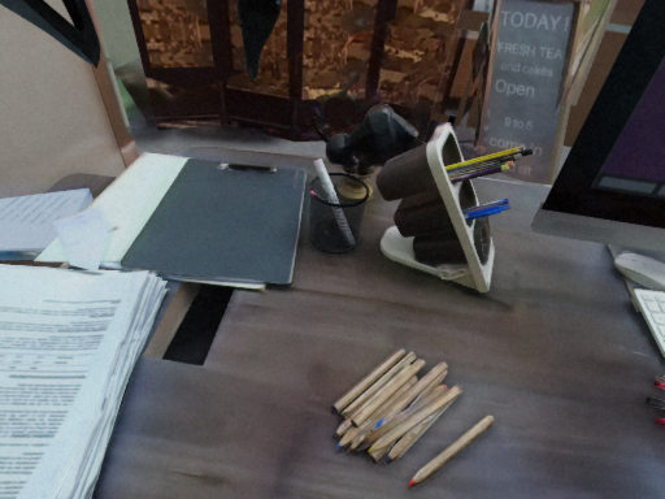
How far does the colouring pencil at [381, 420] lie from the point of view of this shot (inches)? 14.6
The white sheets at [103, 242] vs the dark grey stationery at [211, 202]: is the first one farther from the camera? No.
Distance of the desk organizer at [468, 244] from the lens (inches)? 19.3
